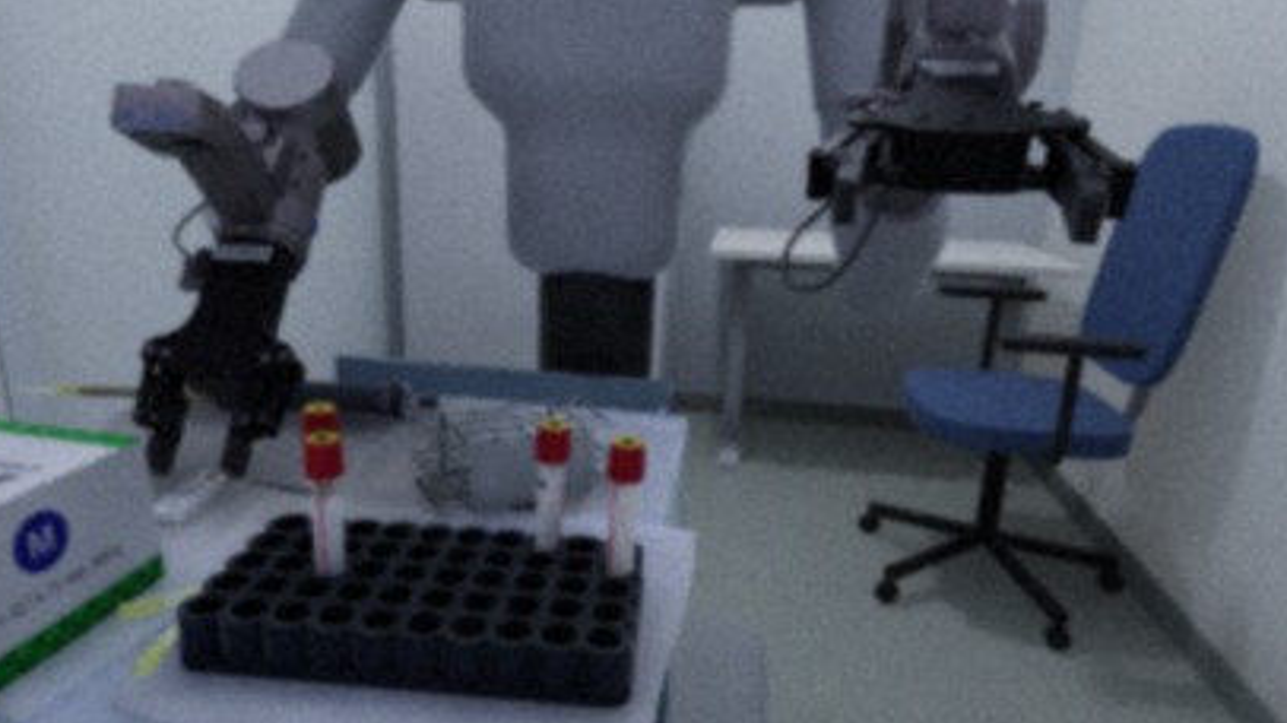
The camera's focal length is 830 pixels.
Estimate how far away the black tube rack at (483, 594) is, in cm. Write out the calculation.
Actual size: about 18.7 cm
Edge pixels: (203, 588), (639, 626)
Size in the image = sqrt((639 - 203)^2 + (626 - 588)^2) = 438 px
Distance = focal length * actual size / size in the image = 830 * 18.7 / 438 = 35.4 cm
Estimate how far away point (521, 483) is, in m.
0.479
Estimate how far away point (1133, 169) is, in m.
0.287
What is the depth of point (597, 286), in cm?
85.7
